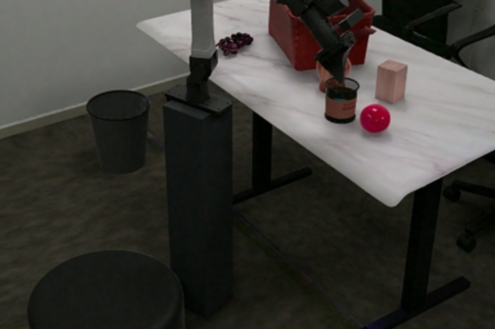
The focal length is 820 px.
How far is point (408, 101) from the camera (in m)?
2.31
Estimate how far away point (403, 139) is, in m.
2.13
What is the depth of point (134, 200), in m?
3.16
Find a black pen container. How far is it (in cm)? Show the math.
Position in the image: (335, 106)
Edges: (325, 100), (356, 100)
Span in the image = 356 - 325 = 31 px
True span: about 8.1 cm
Depth = focal length * true span / span in the image = 820 * 8.1 / 31 = 214.3 cm
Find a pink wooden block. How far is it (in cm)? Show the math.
Position in the image: (396, 74)
Edges: (388, 103), (393, 60)
Span in the image = sqrt((393 - 388)^2 + (103 - 60)^2) = 43 px
True span: about 11.9 cm
Depth = focal length * true span / span in the image = 820 * 11.9 / 43 = 226.9 cm
